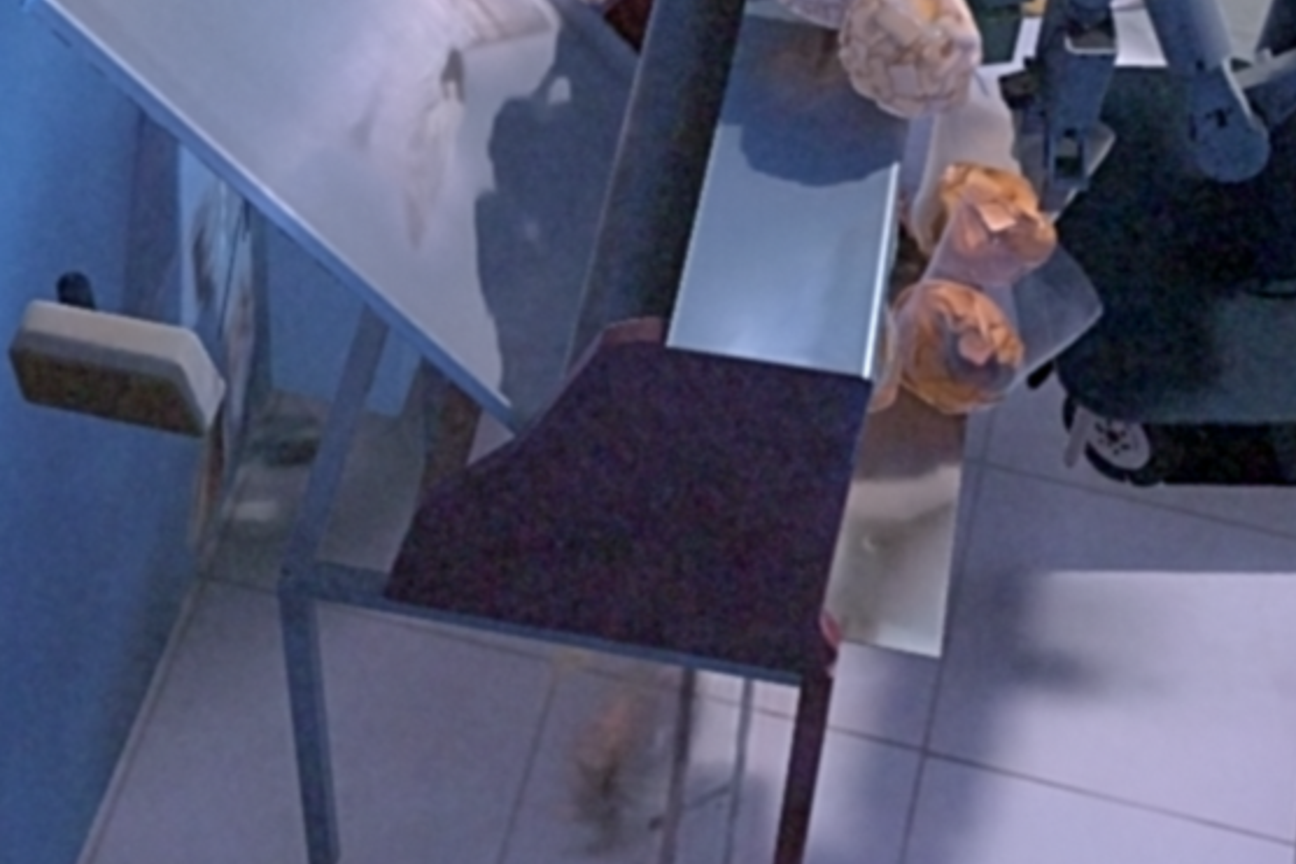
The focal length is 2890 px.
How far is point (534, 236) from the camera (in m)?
2.47
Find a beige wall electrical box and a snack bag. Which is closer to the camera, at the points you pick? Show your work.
Beige wall electrical box: pixel (50, 352), depth ≈ 198.6 cm
Snack bag: pixel (1005, 329), depth ≈ 252.1 cm
Compare the depths: 198.6 < 252.1
Closer: beige wall electrical box
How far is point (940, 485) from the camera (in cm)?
258.5
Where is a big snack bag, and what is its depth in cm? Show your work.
Pixel: (938, 43)
Opposite edges: (839, 56), (978, 34)
Size in pixels = √((978 - 839)² + (56 - 34)²) = 141 px
Physical size ≈ 10.9 cm
Depth = focal length × physical size / size in pixels = 2890 × 10.9 / 141 = 223.4 cm
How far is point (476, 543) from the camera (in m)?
2.41
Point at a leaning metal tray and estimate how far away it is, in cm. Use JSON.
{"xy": [455, 71], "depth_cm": 244.8}
